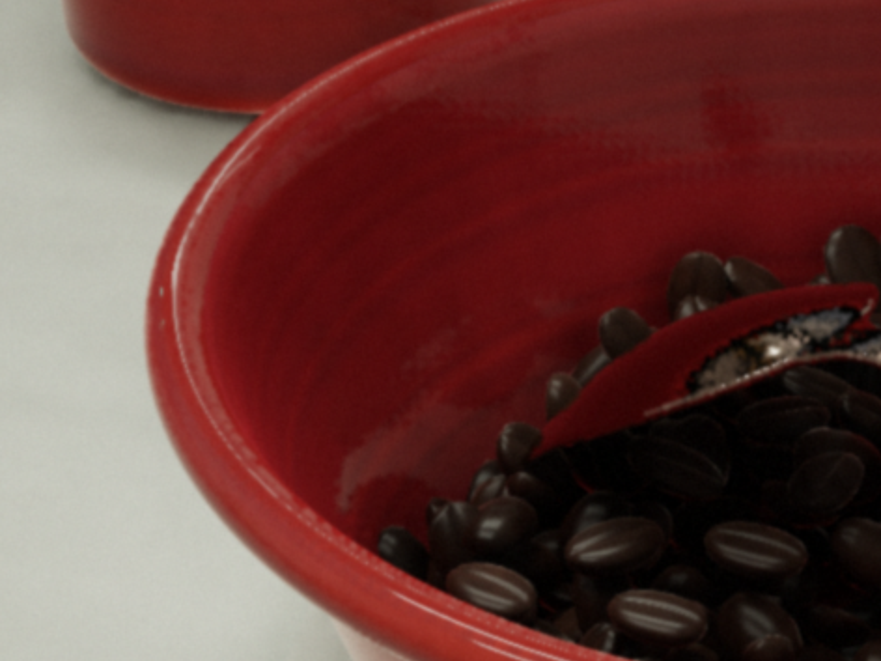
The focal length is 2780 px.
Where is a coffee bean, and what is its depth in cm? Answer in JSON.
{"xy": [766, 421], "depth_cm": 33.8}
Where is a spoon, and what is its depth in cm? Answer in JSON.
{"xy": [669, 372], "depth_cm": 31.4}
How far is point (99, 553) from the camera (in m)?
0.365
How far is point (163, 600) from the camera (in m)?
0.357
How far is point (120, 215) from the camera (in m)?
0.438
